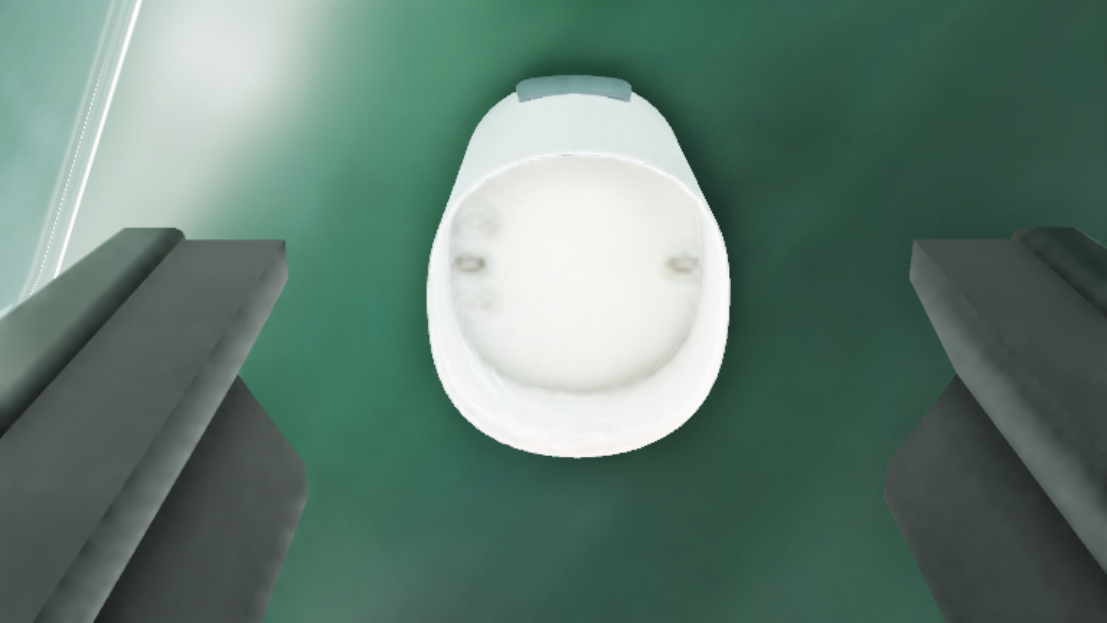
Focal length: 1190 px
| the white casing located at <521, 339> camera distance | 12.2 centimeters |
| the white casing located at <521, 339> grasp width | 2.7 centimeters |
